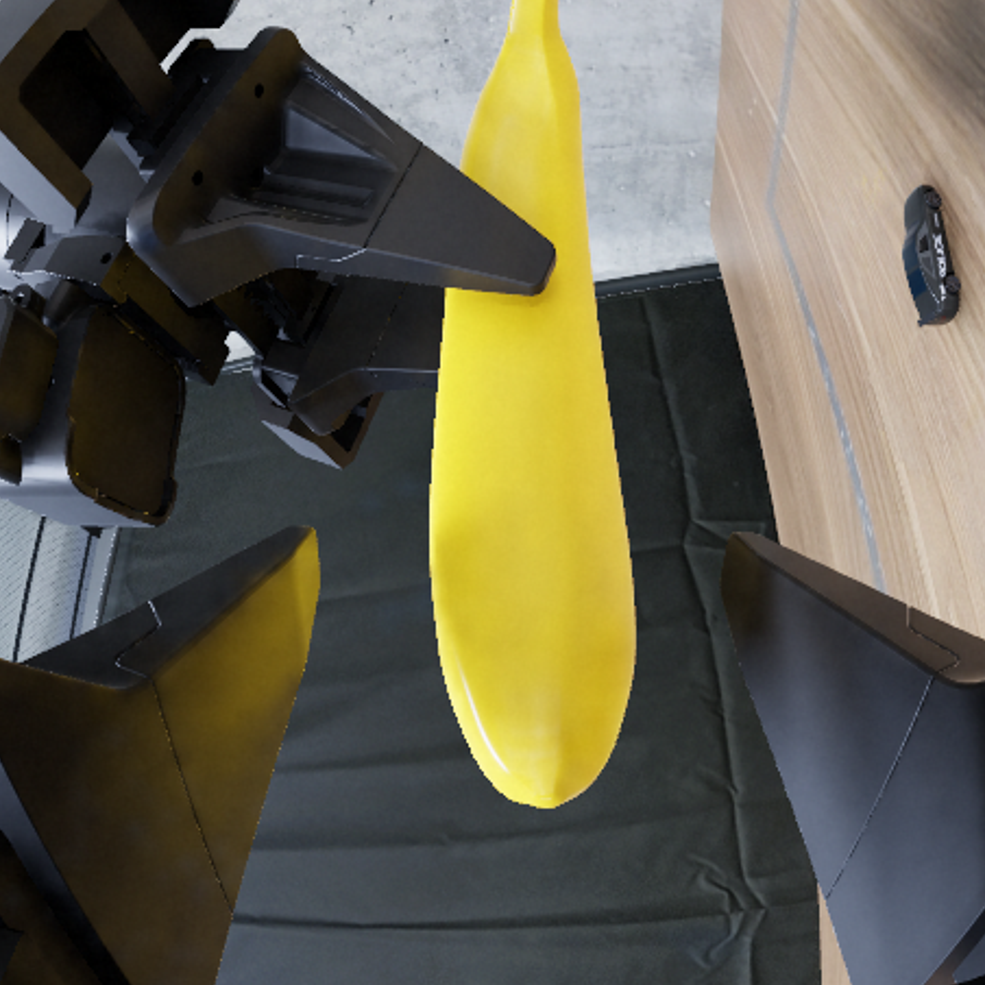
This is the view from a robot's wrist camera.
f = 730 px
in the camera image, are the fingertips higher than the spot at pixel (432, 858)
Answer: Yes.
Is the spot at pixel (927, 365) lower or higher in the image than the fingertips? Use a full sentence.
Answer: The spot at pixel (927, 365) is higher in the image.
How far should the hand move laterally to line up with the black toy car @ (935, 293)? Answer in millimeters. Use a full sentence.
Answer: Taken left-right from the claw, the black toy car @ (935, 293) is located 214 millimeters right.
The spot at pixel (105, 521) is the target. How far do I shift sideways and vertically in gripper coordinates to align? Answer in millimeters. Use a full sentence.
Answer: To center the spot at pixel (105, 521) on the tool axis, the gripper moves 104 millimeters left and 21 millimeters down.
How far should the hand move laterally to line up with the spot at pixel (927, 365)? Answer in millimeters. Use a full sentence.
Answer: Taken left-right from the claw, the spot at pixel (927, 365) is located 240 millimeters right.
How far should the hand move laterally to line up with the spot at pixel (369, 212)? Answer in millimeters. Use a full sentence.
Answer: Taken left-right from the claw, the spot at pixel (369, 212) is located 28 millimeters left.
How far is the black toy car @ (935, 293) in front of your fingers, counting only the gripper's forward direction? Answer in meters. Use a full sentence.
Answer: Counting only the direction the gripper points, the black toy car @ (935, 293) is ahead of the jaw tips by 0.211 meters.
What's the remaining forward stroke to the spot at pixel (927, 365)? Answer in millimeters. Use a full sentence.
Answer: The forward offset of the spot at pixel (927, 365) from the gripper's fingertips along the gripper's pointing direction is 246 millimeters.
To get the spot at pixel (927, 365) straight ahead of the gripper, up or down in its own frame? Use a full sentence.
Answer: In the tool frame, pointing straight at the spot at pixel (927, 365) requires the gripper to move down.
